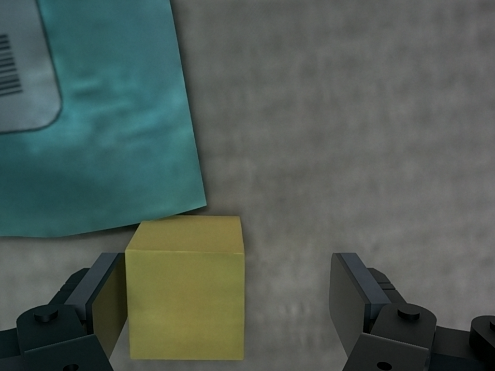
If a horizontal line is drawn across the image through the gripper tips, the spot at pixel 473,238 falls above it.
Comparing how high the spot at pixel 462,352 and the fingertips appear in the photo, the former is lower.
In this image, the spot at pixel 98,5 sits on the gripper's left.
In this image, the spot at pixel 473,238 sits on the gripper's right.
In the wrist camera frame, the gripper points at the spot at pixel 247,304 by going down.
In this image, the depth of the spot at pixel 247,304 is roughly 18 cm.
